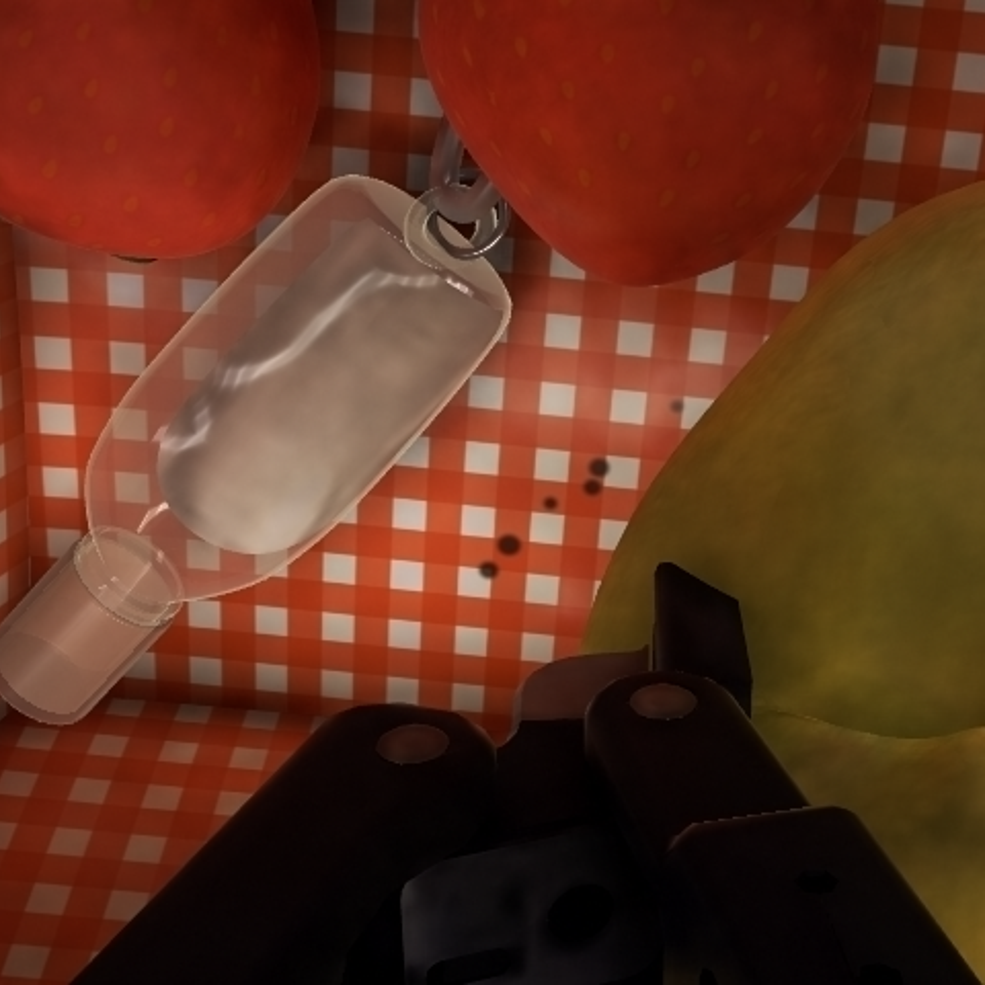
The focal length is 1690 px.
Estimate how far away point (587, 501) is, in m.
0.258
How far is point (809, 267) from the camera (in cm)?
24.2
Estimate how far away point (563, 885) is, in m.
0.120
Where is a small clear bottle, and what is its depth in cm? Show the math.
Pixel: (304, 374)
Edge pixels: (212, 295), (387, 470)
Apparent size = √((387 - 212)² + (470 - 295)²) = 247 px
True size ≈ 3.5 cm
Distance = focal length × true size / apparent size = 1690 × 3.5 / 247 = 23.9 cm
